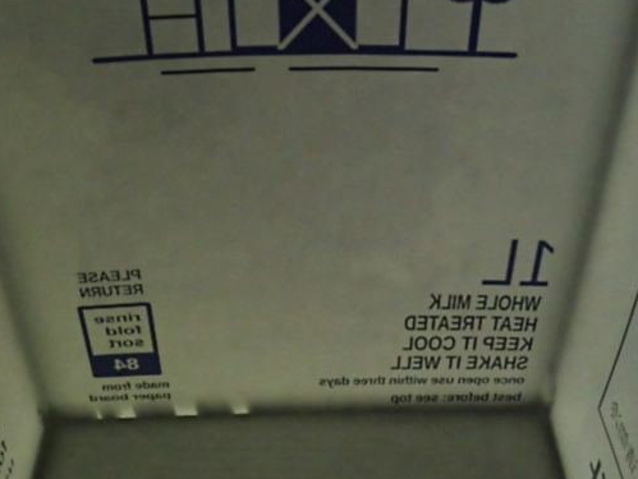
[INFO] depth at pixel (293,143): 4.0 inches
[INFO] distance from camera to pixel (497,144): 4.0 inches
[INFO] camera-to-pixel (180,63) distance: 3.7 inches
[INFO] true distance pixel (293,143) to pixel (394,86): 0.5 inches
[INFO] camera proximity pixel (22,409) vs pixel (629,319): pixel (629,319)
[INFO] pixel (394,86) distance from viewpoint: 3.8 inches
[INFO] straight-line distance pixel (497,144) to pixel (180,63): 1.4 inches
